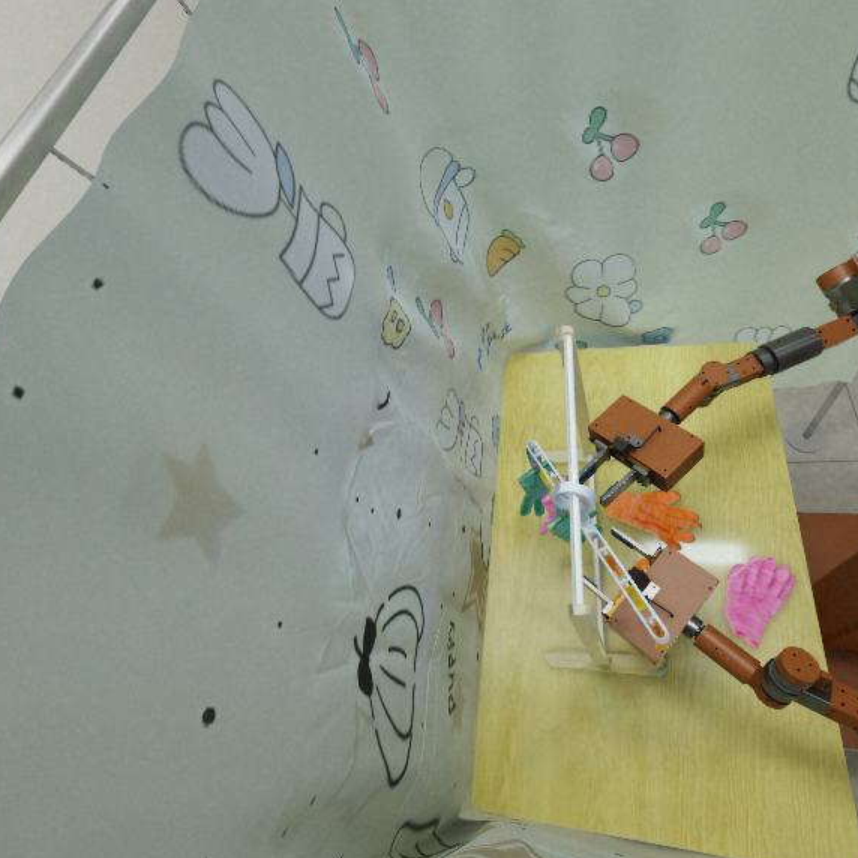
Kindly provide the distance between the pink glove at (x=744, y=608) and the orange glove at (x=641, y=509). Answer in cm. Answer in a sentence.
The direct distance between the pink glove at (x=744, y=608) and the orange glove at (x=641, y=509) works out to 25.1 centimeters.
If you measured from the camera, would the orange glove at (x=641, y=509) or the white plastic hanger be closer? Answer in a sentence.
Of the orange glove at (x=641, y=509) and the white plastic hanger, the camera is closer to the white plastic hanger.
